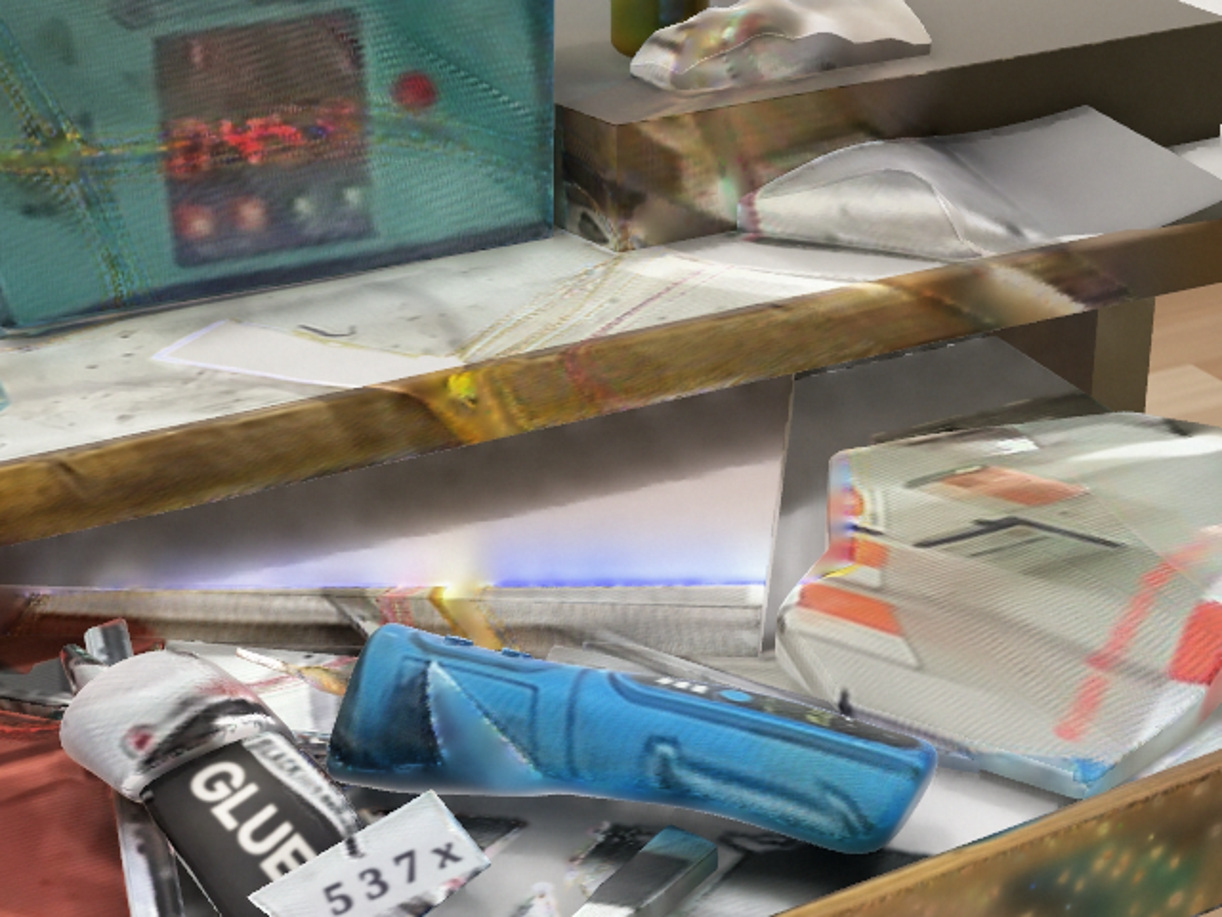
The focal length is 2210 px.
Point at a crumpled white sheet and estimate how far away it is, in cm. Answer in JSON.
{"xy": [1085, 159], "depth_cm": 60.3}
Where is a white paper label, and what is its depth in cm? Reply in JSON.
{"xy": [396, 856], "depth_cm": 41.8}
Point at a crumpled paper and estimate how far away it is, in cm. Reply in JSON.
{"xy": [757, 41], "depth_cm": 59.3}
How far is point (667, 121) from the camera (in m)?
0.57
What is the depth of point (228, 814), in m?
0.43
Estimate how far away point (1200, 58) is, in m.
0.63
